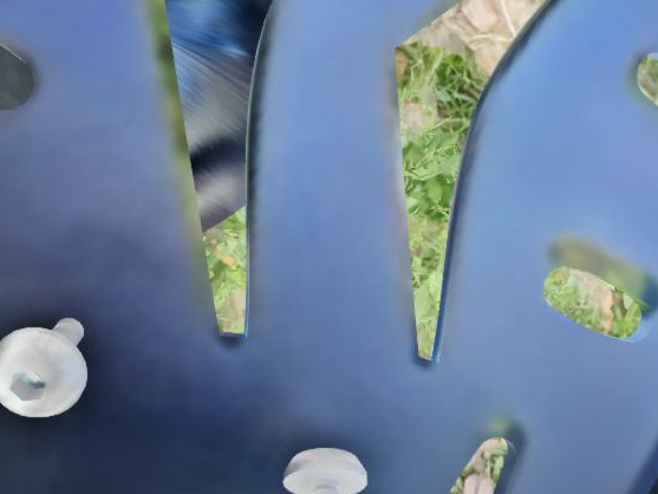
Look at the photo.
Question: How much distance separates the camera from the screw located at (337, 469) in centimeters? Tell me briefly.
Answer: Roughly 9.3 cm from the viewpoint.

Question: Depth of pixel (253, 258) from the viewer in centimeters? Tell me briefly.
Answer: 10.4 cm from the camera.

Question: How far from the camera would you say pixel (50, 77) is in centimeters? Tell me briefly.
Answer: Depth: 9.4 cm.

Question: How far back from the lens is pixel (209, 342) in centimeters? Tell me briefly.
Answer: Roughly 10.4 cm from the viewpoint.

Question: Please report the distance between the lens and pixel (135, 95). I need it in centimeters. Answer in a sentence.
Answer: That's 9.7 cm.

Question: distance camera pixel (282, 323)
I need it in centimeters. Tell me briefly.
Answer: Roughly 10.6 cm.

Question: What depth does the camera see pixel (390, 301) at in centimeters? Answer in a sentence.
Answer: I'd estimate 11.0 cm.

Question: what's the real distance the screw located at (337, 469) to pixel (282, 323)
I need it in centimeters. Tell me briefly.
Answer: ~2.3 cm

